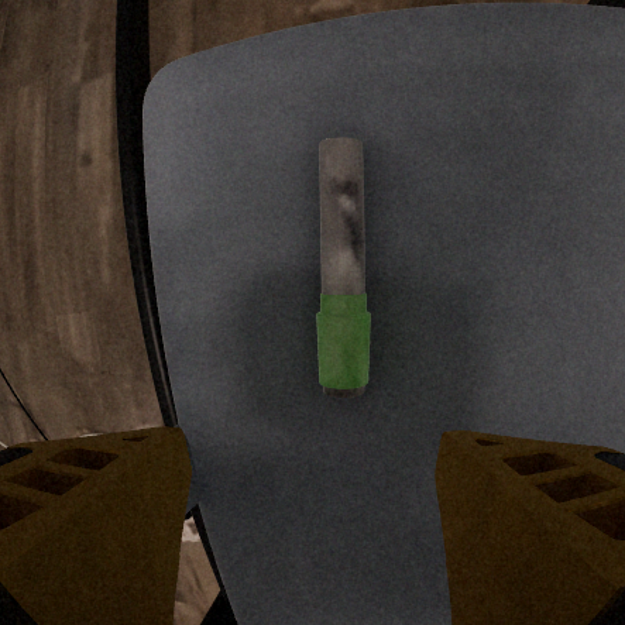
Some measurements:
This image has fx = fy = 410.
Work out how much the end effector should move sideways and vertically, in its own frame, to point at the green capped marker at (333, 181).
right: 0.7 cm, up: 5.7 cm

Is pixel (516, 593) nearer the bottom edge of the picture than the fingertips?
yes

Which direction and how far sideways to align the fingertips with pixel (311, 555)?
left: 0.3 cm

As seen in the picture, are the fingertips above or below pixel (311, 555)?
above

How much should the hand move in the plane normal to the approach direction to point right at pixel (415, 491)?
right: 4.4 cm, down: 7.2 cm

